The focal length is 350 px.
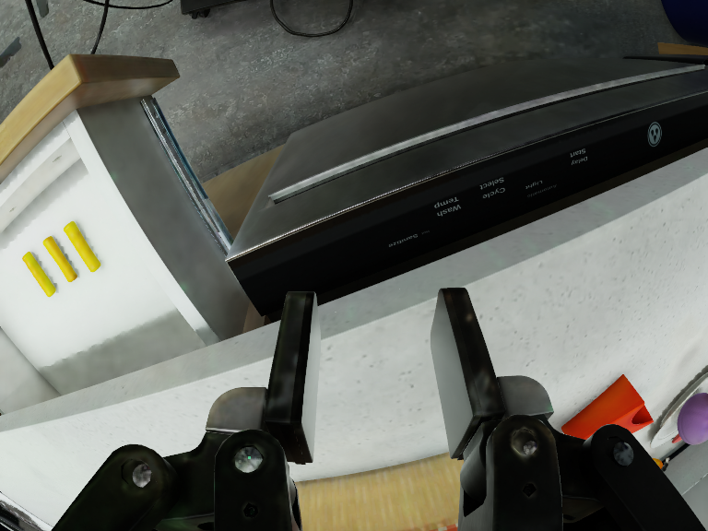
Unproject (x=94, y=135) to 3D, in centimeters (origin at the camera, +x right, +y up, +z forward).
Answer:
(-15.3, 7.7, 15.9)

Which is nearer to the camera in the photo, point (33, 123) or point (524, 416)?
point (524, 416)

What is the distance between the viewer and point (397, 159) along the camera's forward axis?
0.242 meters

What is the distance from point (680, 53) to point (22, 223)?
1.772 m

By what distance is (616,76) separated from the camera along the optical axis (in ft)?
0.922

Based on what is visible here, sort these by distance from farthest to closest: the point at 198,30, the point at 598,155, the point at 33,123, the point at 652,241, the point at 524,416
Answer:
1. the point at 198,30
2. the point at 598,155
3. the point at 652,241
4. the point at 33,123
5. the point at 524,416

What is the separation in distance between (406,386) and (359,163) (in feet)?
0.610

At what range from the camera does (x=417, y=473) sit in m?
0.209

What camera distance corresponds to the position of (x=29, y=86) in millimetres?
685

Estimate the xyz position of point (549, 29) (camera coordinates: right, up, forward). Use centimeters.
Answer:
(60.8, 73.1, 80.8)

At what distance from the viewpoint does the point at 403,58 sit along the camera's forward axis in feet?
2.765

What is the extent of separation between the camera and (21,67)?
0.645m

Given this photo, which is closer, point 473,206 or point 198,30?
point 473,206

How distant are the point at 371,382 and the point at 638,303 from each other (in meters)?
0.178

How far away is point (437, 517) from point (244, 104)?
38.14 inches

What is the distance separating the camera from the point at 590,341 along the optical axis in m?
0.184

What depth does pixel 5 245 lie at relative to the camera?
0.258 meters
